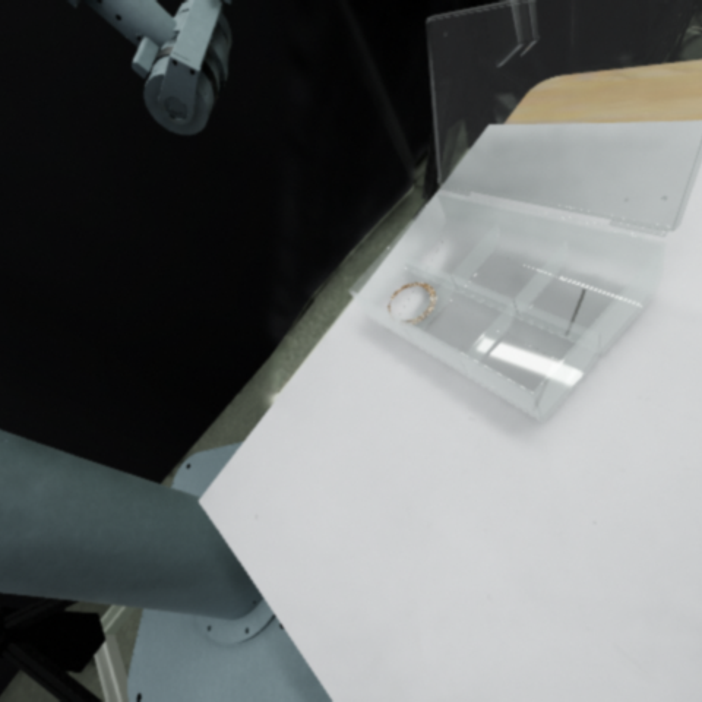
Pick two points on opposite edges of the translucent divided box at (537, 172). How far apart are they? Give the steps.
Actual size ≈ 18.3 cm
Edge pixels: (434, 138), (681, 221)
Apparent size = √((681 - 434)² + (221 - 138)²) = 261 px
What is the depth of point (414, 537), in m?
0.275
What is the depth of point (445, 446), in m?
0.294
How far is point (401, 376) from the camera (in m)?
0.343
